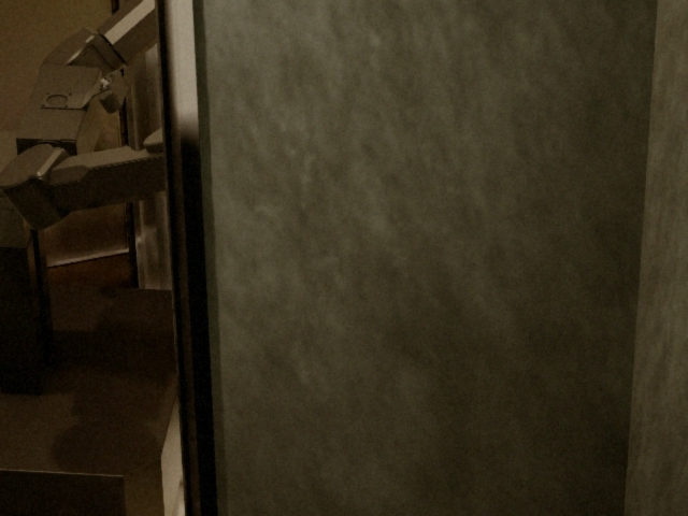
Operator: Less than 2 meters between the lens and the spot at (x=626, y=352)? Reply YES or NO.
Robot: NO
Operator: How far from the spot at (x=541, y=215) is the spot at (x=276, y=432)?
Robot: 0.59 meters
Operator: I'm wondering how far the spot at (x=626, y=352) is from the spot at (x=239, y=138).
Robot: 0.91 meters
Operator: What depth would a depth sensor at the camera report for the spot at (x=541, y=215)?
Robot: 4.36 meters
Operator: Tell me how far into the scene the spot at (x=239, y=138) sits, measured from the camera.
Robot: 4.08 meters
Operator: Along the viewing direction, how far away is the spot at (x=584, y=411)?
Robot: 4.63 meters
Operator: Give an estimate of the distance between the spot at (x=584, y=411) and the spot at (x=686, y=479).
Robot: 0.26 meters
